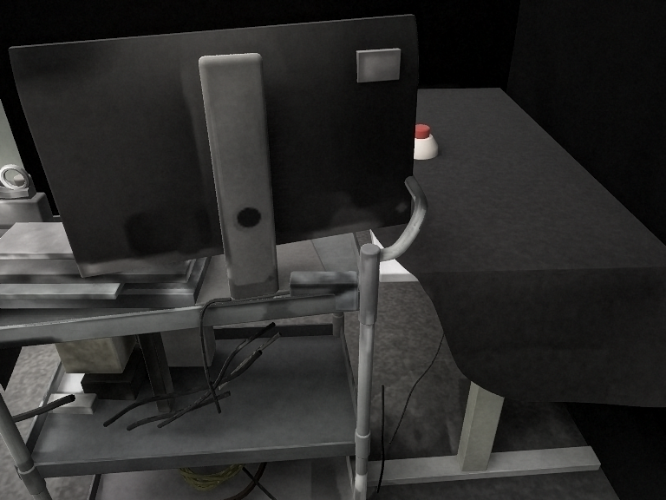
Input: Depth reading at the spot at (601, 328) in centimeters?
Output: Roughly 105 centimetres.
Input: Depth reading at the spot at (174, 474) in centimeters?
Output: Roughly 138 centimetres.
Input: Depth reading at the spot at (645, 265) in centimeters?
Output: Roughly 104 centimetres.
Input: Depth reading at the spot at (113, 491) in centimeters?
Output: Roughly 134 centimetres.
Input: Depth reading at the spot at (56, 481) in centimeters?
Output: Roughly 150 centimetres.
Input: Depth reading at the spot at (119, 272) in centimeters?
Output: Roughly 84 centimetres.
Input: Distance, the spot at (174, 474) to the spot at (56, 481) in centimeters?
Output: 39 centimetres or so.
